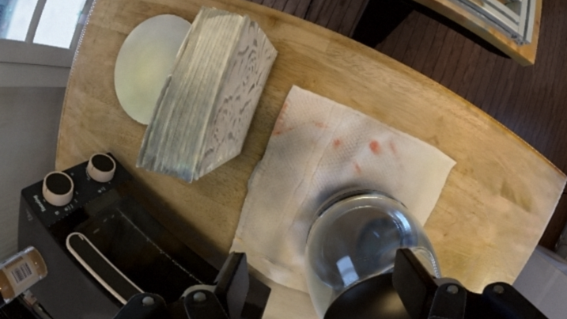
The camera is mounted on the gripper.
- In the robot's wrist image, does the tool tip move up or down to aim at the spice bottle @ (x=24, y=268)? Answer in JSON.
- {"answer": "down"}
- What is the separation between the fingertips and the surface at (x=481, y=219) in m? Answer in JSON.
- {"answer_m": 0.391}
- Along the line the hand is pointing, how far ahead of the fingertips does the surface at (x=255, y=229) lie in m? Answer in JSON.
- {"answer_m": 0.252}
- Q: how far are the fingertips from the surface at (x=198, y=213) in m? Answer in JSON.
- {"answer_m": 0.321}
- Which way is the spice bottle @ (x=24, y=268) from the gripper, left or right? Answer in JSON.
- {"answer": "left"}
